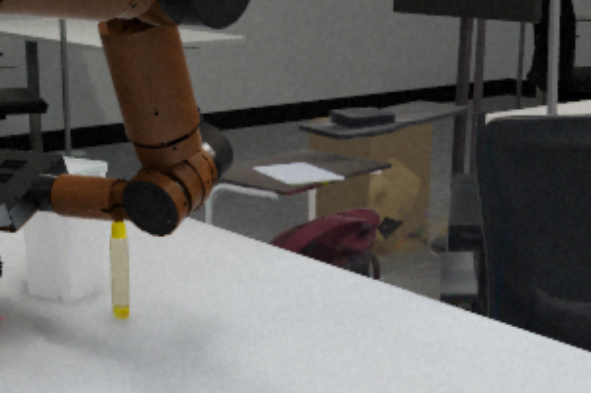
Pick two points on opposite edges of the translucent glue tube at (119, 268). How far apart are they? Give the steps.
Actual span ≈ 10.7 cm
Endpoints: (119, 239), (119, 318)
Span in the image = 318 - 239 = 79 px
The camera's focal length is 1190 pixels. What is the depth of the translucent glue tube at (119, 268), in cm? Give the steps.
Depth = focal length * actual span / span in the image = 1190 * 10.7 / 79 = 161.2 cm
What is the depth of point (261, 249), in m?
1.90
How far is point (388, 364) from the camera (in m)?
1.40
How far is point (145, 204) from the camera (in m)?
1.36
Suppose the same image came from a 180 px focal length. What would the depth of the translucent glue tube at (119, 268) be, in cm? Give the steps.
Depth = focal length * actual span / span in the image = 180 * 10.7 / 79 = 24.4 cm
